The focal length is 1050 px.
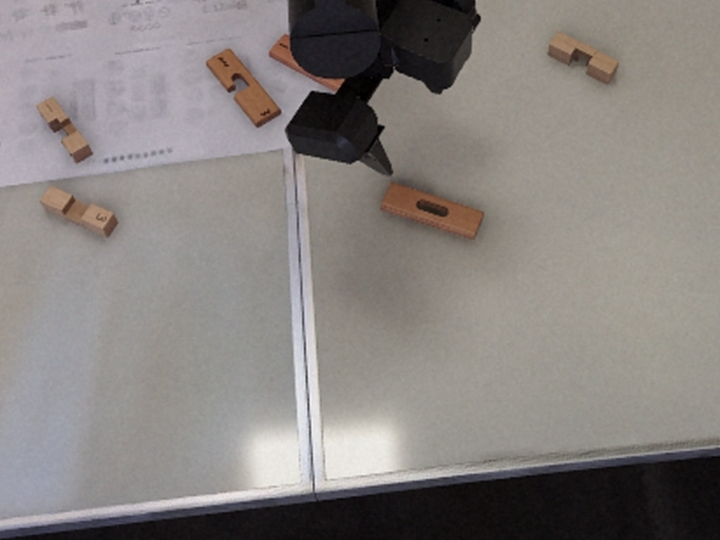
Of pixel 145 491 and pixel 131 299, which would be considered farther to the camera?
pixel 131 299

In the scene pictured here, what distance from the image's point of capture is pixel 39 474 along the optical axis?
0.86m

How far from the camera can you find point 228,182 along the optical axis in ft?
3.19

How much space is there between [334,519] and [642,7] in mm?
856

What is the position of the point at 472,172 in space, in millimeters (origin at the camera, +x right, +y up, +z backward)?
(104, 90, -961)

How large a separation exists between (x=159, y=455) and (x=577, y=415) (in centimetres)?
34.3

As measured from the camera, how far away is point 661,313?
2.911ft

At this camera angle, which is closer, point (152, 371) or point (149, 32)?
point (152, 371)

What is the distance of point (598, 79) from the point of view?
1.00 meters

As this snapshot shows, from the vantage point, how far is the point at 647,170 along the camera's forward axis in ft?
3.12

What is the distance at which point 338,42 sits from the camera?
66.0 centimetres

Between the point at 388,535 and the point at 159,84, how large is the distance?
0.78 meters

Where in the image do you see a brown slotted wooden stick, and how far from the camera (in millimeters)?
(463, 224), 926 millimeters

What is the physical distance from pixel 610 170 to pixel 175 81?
0.42 m

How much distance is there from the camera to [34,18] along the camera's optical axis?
1.07 meters

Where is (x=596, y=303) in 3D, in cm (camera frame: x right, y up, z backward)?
(20.5, -2.9, -89.5)

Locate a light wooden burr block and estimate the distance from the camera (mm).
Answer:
(67,212), 955 mm

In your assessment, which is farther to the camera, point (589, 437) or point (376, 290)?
point (376, 290)

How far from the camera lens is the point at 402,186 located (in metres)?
0.95
